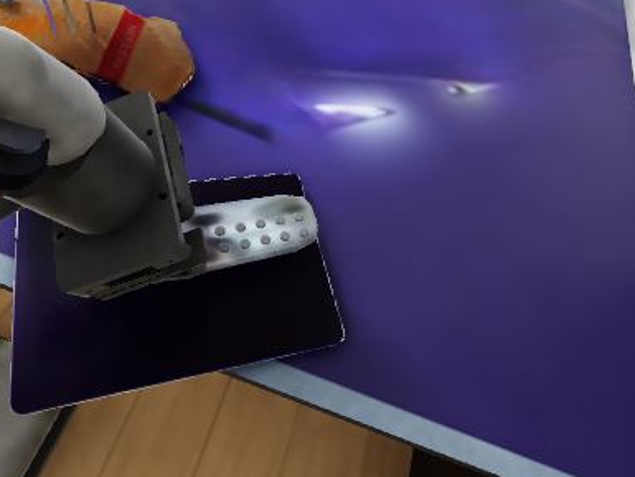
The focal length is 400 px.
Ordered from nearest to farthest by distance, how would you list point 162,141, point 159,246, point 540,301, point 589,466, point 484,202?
point 159,246 < point 162,141 < point 589,466 < point 540,301 < point 484,202

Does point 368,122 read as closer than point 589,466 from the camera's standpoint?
No

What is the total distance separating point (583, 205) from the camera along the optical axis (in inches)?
19.93

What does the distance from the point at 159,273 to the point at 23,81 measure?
127 millimetres

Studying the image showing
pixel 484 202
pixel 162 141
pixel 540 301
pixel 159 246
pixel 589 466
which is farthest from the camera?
pixel 484 202

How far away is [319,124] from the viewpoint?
0.447 m

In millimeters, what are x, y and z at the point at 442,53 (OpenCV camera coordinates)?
(172, -260, 564)

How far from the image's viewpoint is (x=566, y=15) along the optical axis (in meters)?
0.702

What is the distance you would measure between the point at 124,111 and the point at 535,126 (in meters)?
0.522

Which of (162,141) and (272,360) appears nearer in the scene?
(162,141)

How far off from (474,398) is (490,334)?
6.4cm

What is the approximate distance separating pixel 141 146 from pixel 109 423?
931 millimetres

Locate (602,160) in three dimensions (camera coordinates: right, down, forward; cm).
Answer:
(37.4, -10.5, 55.4)

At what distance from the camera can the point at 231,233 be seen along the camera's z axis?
11.85 inches

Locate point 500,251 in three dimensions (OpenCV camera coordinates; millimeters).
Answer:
(191, 12, 440)

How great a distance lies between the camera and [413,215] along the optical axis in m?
0.429

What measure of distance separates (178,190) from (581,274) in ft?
1.447

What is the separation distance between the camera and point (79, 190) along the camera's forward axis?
6.28 inches

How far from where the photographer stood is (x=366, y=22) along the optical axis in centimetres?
54.9

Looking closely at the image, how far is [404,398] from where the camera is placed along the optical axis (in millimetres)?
345

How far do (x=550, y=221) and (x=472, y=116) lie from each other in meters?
0.160

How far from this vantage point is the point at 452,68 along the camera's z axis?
555 millimetres
